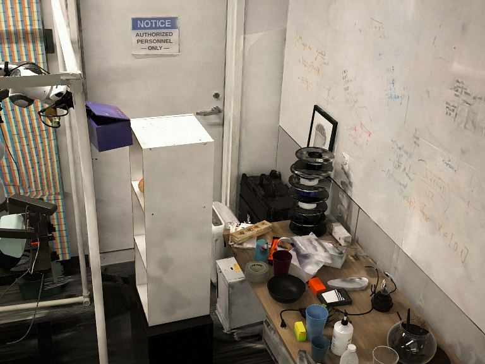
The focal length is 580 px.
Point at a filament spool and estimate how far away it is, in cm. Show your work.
Location: (300, 197)
Opposite edges: (288, 192), (328, 196)
Apparent size = sqrt((328 - 288)^2 + (196 - 192)^2) = 40 px
Physical size ≈ 20.3 cm
Distance from the camera = focal length * physical size / apparent size = 580 * 20.3 / 40 = 294.4 cm
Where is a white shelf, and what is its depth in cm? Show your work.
Location: (161, 240)
Opposite edges: (170, 115), (179, 320)
Apparent size = sqrt((179 - 170)^2 + (320 - 115)^2) = 205 px
Physical size ≈ 95.8 cm
Distance from the camera = focal length * physical size / apparent size = 580 * 95.8 / 205 = 271.0 cm
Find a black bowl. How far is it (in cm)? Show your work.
Location: (279, 291)
Opposite edges: (267, 289), (305, 289)
Apparent size = 305 - 267 = 38 px
Physical size ≈ 16.6 cm
Distance from the camera = focal length * physical size / apparent size = 580 * 16.6 / 38 = 253.4 cm
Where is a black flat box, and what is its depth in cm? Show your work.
Location: (329, 296)
Opposite edges: (319, 299), (349, 296)
Apparent size = sqrt((349 - 319)^2 + (299 - 296)^2) = 30 px
Physical size ≈ 13.6 cm
Distance from the camera = focal length * physical size / apparent size = 580 * 13.6 / 30 = 262.9 cm
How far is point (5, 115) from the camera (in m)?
3.144
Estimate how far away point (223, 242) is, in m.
3.554
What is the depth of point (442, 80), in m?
2.191
